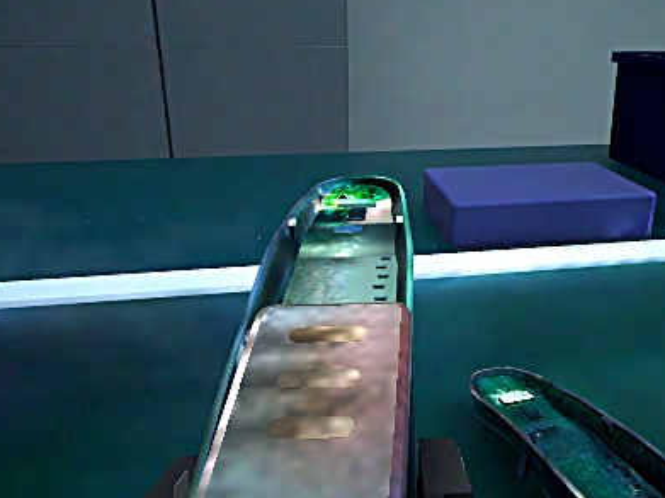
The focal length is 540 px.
To be level with the purple case near (599,203), the gripper must still advance 388 millimetres.
The lateral move that lines the hand up with the purple case near (599,203) is 205 millimetres to the right.
